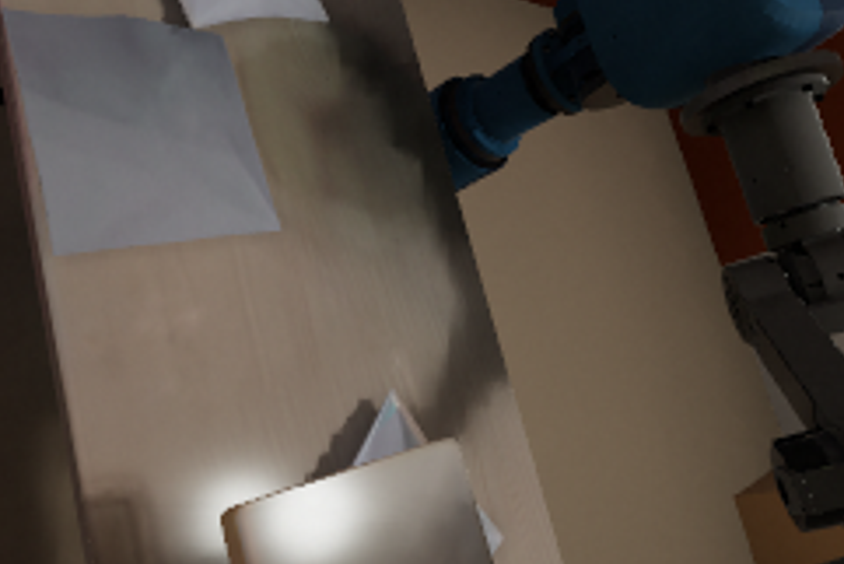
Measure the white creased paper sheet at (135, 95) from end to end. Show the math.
Real size ≈ 21.6 cm
Opposite edges: (118, 14), (166, 241)
Apparent size = √((166 - 118)² + (241 - 14)²) = 232 px
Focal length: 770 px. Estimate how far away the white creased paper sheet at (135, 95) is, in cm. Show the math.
Distance from the camera = focal length × real size / apparent size = 770 × 21.6 / 232 = 71.7 cm
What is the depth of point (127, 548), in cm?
56.4
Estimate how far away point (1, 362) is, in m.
1.225
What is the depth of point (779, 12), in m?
0.730
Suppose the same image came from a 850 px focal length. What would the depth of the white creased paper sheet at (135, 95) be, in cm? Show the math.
Distance from the camera = focal length × real size / apparent size = 850 × 21.6 / 232 = 79.1 cm
